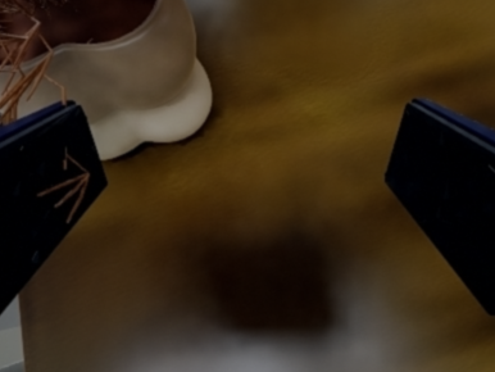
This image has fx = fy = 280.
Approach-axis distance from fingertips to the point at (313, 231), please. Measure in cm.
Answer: Around 5 cm
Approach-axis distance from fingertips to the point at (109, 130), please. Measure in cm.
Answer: Around 6 cm
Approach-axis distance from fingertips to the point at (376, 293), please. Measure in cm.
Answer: Around 2 cm
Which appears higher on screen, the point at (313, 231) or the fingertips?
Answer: The fingertips
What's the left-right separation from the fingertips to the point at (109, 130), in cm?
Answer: 7 cm left
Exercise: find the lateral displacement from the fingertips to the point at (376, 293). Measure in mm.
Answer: 71 mm right
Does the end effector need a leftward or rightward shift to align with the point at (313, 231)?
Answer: Right
